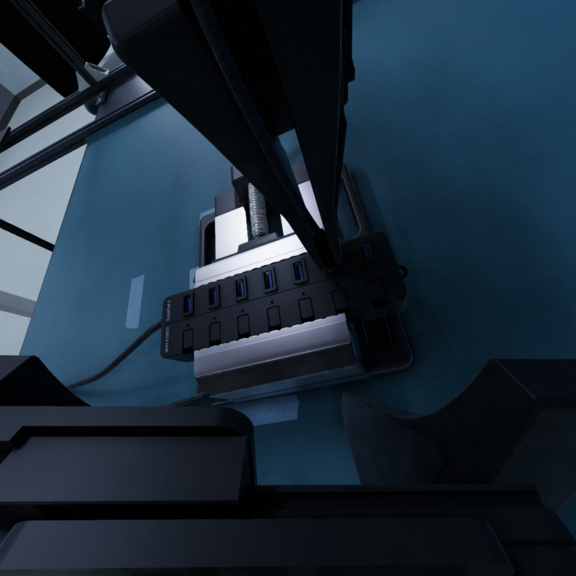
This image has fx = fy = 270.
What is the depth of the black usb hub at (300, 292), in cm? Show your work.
True span: about 16.5 cm
Edge pixels: (161, 326), (406, 267)
Apparent span = sqrt((406 - 161)^2 + (326 - 267)^2) = 252 px
Distance = focal length * true span / apparent span = 270 * 16.5 / 252 = 17.7 cm
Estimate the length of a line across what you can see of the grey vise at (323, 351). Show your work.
True span: about 13.8 cm
Edge pixels: (194, 375), (405, 336)
Apparent span = sqrt((405 - 194)^2 + (375 - 336)^2) = 215 px
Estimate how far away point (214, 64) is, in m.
0.074
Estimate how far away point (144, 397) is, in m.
0.246
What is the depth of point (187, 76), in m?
0.075
